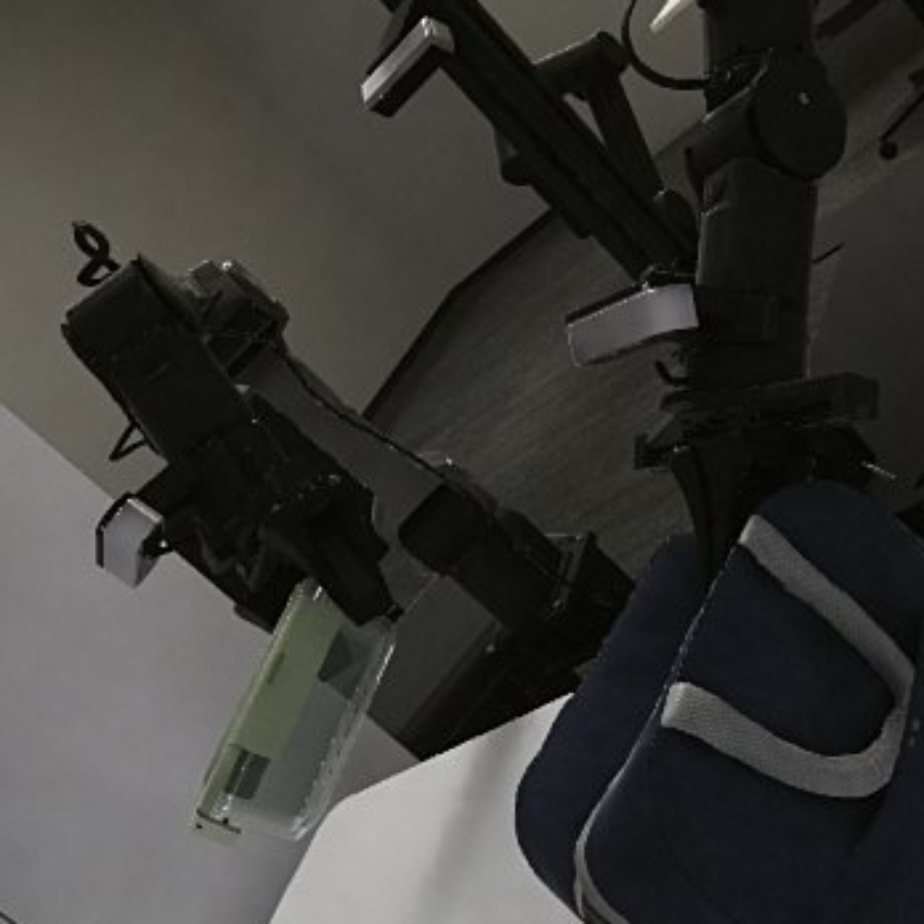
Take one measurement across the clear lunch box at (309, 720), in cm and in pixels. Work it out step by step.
Real span ≈ 11.7 cm
Endpoints: (257, 833), (354, 624)
Apparent span = √((354 - 257)² + (833 - 624)²) = 230 px
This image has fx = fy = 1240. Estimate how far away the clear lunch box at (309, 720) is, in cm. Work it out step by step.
Depth = focal length × real span / apparent span = 1240 × 11.7 / 230 = 63.1 cm
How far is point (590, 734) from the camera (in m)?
0.544
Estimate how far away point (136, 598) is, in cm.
124.5
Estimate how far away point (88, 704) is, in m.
1.161
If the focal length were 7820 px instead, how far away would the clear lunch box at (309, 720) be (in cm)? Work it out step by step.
Depth = focal length × real span / apparent span = 7820 × 11.7 / 230 = 397.8 cm
